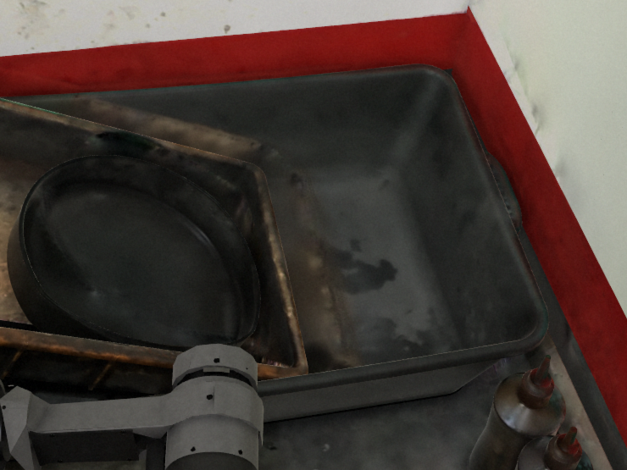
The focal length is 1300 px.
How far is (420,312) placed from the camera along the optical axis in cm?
133.2

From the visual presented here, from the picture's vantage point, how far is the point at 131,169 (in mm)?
1285

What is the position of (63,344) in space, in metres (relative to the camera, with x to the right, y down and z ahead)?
(-0.203, 0.089, 1.086)

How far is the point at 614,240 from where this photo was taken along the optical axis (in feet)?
3.649

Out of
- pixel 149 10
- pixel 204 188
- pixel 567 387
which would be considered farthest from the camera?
pixel 204 188

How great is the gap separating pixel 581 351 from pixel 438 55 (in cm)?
38.2

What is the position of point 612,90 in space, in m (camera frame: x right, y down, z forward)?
(0.250, -0.121, 1.076)

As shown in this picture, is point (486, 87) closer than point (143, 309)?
No

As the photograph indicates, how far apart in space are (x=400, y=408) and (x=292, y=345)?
0.135 metres

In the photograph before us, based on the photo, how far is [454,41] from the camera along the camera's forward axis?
55.14 inches

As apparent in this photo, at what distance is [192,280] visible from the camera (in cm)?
127.2

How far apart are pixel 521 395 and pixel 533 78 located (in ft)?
1.013

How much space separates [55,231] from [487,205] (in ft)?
1.356

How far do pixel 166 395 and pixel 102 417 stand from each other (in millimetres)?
42

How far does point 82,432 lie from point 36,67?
0.529m

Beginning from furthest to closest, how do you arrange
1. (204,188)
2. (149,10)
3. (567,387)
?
(204,188), (149,10), (567,387)

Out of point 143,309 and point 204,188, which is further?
point 204,188

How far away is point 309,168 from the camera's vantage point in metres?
1.427

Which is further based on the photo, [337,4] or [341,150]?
[341,150]

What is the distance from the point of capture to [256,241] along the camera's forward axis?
130.6 cm

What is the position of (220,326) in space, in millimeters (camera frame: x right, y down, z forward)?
(-88, 87, 1253)

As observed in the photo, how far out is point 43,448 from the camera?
866mm

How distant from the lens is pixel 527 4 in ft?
3.991
